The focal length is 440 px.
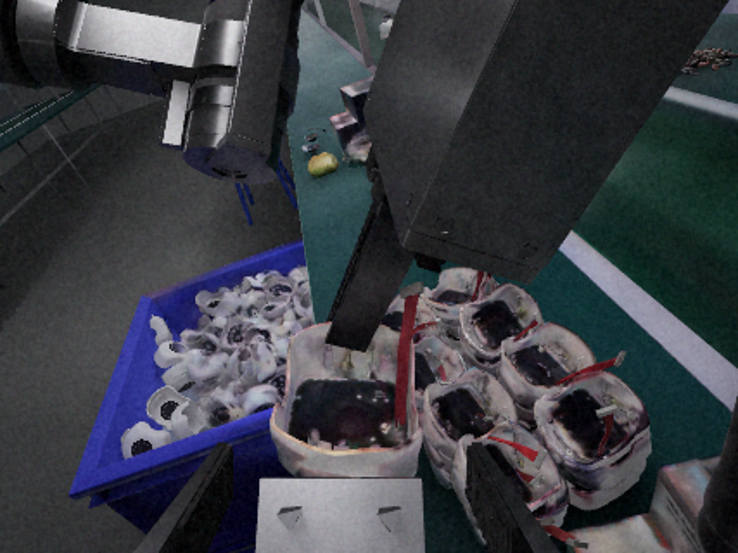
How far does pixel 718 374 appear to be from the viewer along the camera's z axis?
478 mm

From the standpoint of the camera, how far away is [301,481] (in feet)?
0.239

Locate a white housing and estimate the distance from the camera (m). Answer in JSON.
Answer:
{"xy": [522, 317], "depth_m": 0.516}

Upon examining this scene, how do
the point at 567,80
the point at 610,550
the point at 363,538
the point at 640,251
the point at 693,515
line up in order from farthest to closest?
the point at 640,251
the point at 610,550
the point at 693,515
the point at 567,80
the point at 363,538

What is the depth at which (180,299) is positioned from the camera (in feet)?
3.757

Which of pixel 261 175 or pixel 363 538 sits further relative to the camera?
pixel 261 175

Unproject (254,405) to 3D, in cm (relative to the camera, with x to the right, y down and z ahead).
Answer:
(-20.7, 23.2, 78.6)

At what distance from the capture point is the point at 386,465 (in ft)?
0.604

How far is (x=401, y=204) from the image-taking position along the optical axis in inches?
5.17

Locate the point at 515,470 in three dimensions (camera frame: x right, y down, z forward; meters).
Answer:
(0.128, 0.170, 0.388)

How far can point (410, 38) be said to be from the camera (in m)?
0.181

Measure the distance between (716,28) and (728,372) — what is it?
124.7 cm

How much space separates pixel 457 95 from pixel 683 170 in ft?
2.747

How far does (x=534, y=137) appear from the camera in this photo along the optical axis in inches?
4.26

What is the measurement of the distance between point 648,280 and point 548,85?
2.000ft

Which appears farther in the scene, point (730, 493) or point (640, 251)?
point (640, 251)

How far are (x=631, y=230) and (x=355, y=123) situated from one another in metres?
0.756

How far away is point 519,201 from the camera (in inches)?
4.62
